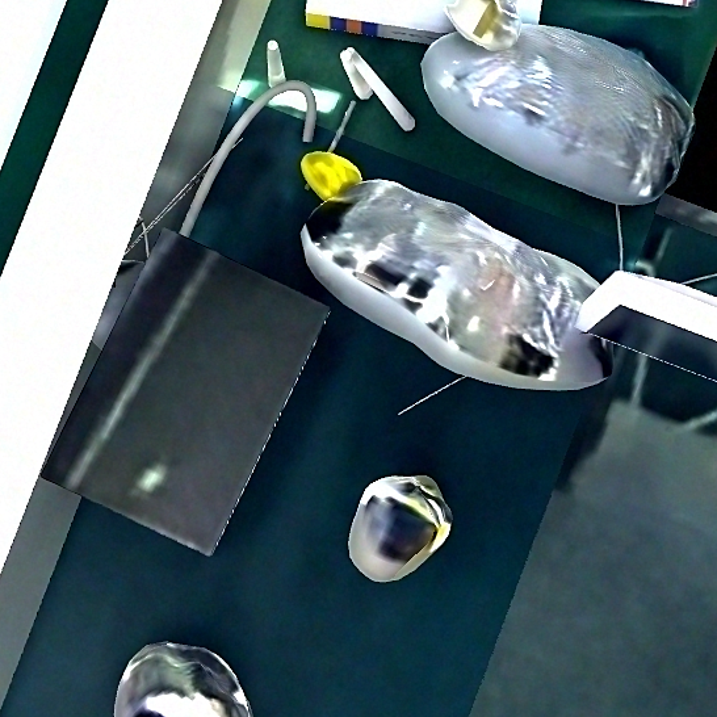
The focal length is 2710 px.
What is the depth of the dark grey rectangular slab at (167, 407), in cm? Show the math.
True size ≈ 23.8 cm
Edges: (116, 513), (237, 262)
Size in pixels = √((237 - 116)² + (513 - 262)²) = 279 px
Distance = focal length · true size / size in pixels = 2710 · 23.8 / 279 = 231.2 cm
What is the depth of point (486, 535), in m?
2.517
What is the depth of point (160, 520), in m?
2.310
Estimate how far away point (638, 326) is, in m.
2.227
